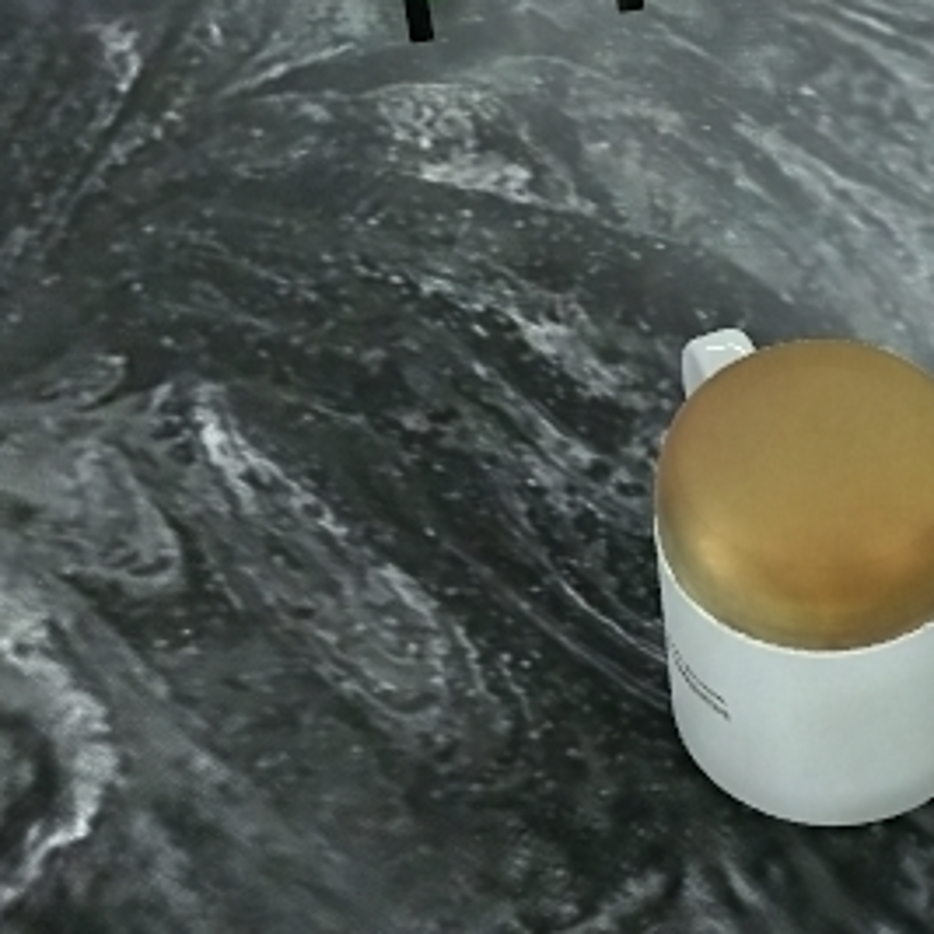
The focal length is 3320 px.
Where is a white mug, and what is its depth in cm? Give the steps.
Position in the image: (844, 676)
Opposite edges: (823, 340), (823, 825)
Apparent span = 825 − 340 = 485 px
Physical span ≈ 13.5 cm
Distance from the camera = focal length × physical span ÷ apparent span = 3320 × 13.5 ÷ 485 = 92.4 cm
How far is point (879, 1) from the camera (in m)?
1.090
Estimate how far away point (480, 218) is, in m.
1.062
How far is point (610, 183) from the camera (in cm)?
106.1
